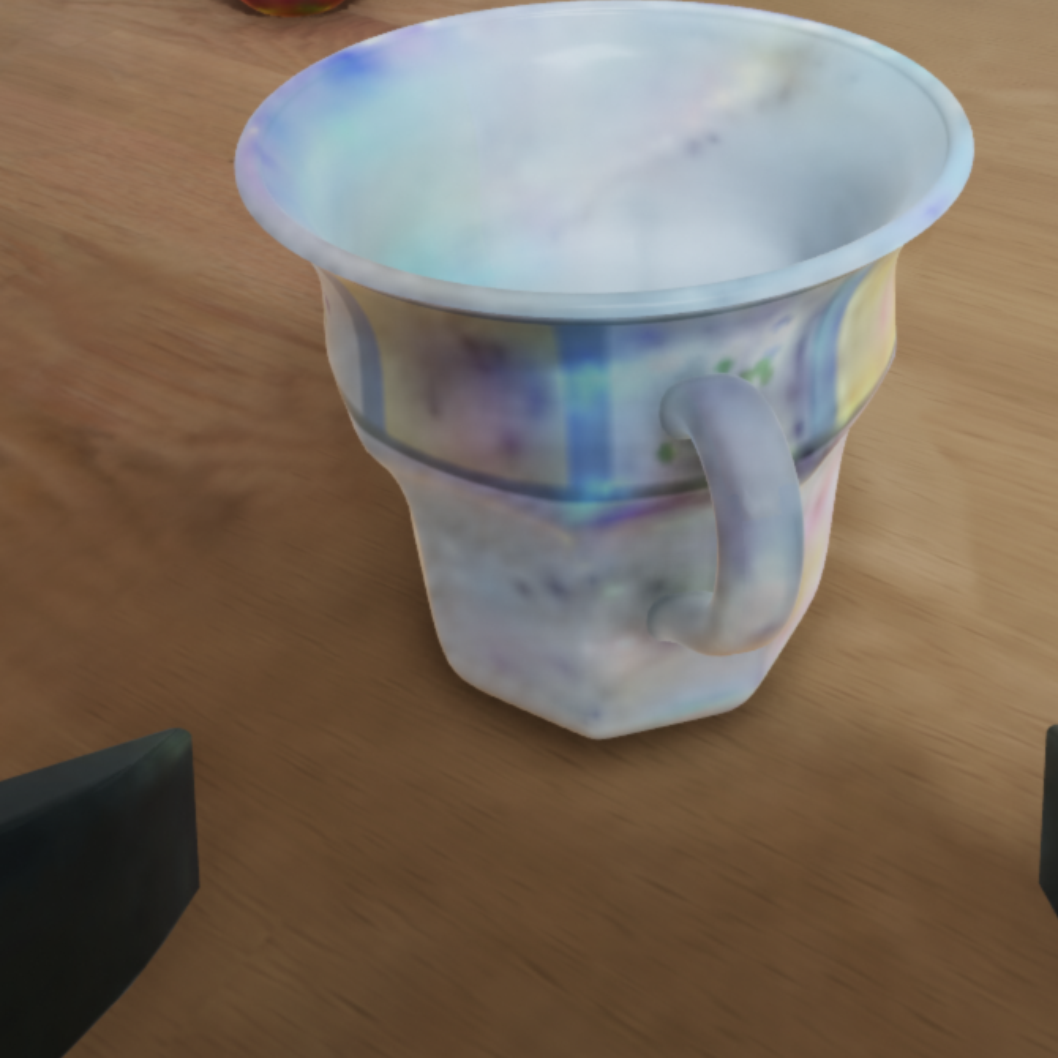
Query: How much jaw opening does the white patterned cup at (x=622, y=267) require? (in mm) Number only.
Result: 69
